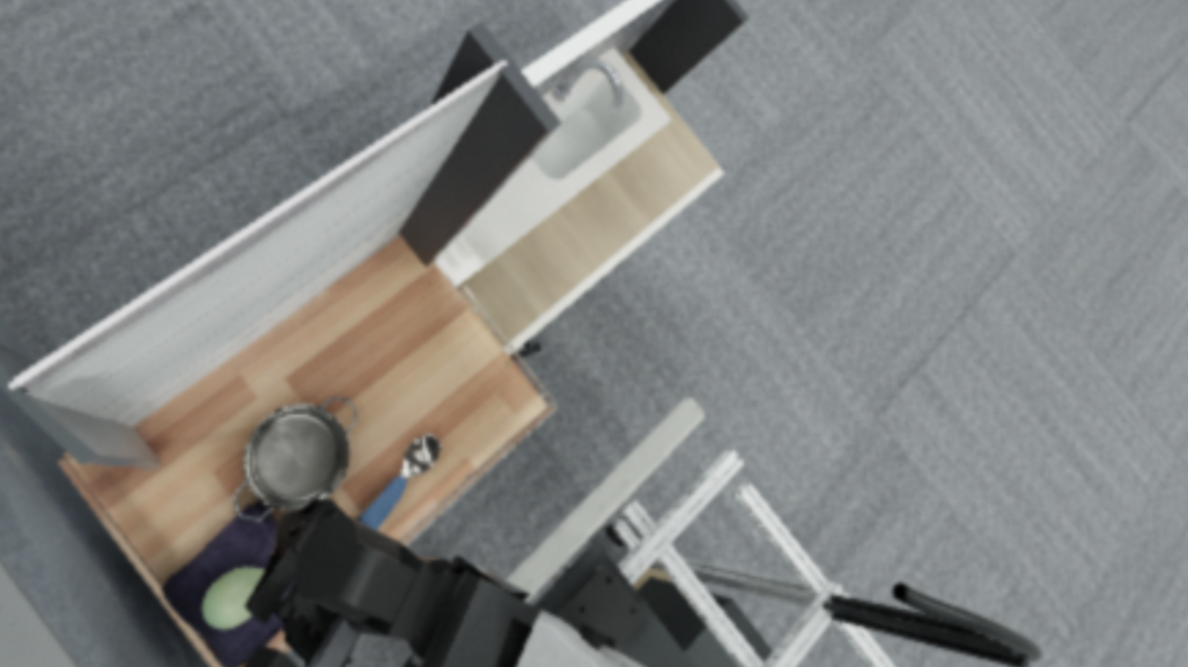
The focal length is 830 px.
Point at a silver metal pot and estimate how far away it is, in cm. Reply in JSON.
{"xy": [297, 446], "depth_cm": 83.3}
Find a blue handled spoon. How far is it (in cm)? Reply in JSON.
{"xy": [421, 459], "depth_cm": 86.5}
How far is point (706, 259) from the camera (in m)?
1.729
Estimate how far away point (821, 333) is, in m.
1.762
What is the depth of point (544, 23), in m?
1.773
